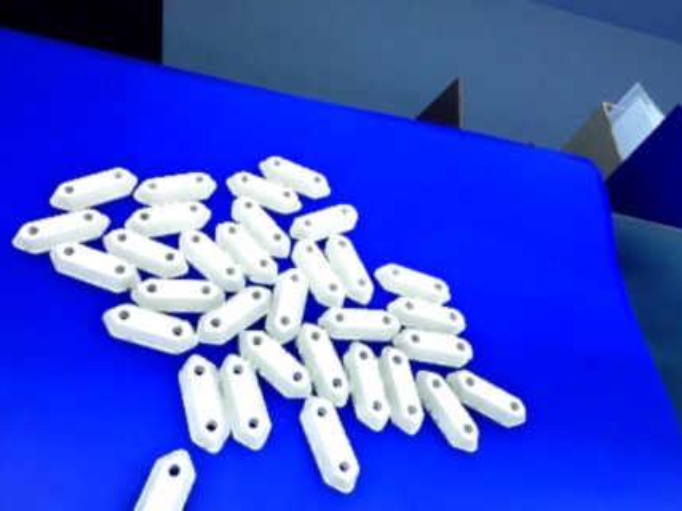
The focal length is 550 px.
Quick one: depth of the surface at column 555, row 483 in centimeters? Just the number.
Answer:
20.2
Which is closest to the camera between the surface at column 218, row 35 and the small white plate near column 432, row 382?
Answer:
small white plate near column 432, row 382
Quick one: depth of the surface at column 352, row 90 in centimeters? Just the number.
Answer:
145.6
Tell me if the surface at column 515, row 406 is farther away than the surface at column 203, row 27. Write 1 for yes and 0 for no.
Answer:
0
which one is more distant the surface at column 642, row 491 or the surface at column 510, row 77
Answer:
surface at column 510, row 77
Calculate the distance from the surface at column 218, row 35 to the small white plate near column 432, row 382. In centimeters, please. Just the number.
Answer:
141.4
